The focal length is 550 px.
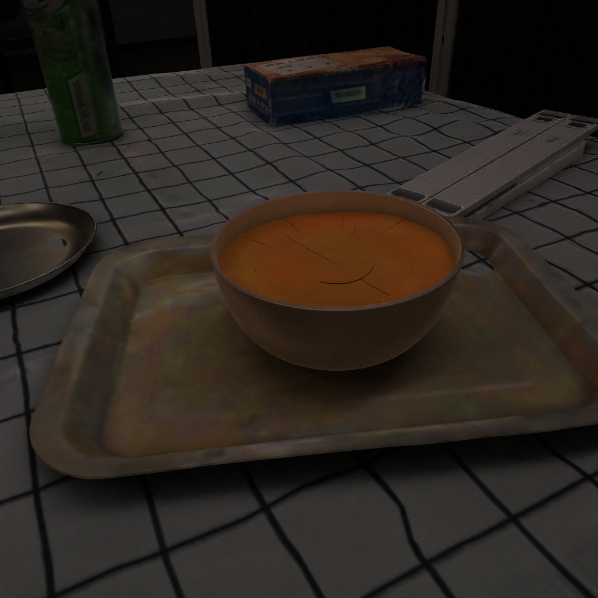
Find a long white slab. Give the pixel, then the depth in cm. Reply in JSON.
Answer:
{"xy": [466, 190], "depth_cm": 40.3}

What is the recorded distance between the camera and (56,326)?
30.5 cm

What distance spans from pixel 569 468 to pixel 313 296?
0.403 feet

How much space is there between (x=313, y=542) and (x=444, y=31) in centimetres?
113.5

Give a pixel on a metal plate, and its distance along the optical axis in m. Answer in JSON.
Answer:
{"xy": [32, 233], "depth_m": 0.401}

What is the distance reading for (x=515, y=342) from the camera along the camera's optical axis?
276 mm

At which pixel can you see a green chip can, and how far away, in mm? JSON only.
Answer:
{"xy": [76, 32], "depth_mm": 522}

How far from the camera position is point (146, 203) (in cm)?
44.4

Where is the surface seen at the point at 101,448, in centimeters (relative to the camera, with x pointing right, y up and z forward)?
(-8.1, -6.1, 22.4)

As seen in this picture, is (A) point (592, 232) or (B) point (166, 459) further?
(A) point (592, 232)

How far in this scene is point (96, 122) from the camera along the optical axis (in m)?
0.569

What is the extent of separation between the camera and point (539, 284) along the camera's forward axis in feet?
0.975

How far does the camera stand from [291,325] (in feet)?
0.710

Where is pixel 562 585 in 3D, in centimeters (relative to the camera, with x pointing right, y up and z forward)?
(8.5, -9.3, 17.7)

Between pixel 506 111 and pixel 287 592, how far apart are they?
1002 millimetres

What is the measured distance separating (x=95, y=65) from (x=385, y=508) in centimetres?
51.8

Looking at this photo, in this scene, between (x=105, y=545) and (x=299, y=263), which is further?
(x=299, y=263)

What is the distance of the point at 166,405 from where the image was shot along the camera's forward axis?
24.6 cm

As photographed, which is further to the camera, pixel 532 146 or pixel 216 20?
pixel 216 20

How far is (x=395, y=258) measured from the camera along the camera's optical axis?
26.1cm
